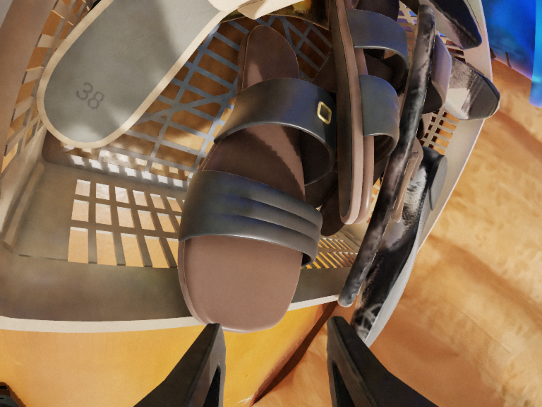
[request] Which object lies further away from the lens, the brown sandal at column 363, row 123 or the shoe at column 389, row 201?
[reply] shoe
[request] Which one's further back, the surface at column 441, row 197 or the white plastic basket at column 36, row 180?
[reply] surface at column 441, row 197
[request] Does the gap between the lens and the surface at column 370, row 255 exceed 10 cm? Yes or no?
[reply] Yes
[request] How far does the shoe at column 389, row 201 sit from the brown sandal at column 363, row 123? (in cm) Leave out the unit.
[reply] 6.6
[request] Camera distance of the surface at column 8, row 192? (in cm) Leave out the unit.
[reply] 8.3
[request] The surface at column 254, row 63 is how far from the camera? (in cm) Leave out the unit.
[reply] 17.1
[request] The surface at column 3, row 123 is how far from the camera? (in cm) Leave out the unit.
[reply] 5.9
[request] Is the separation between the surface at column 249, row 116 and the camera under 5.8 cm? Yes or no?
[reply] No
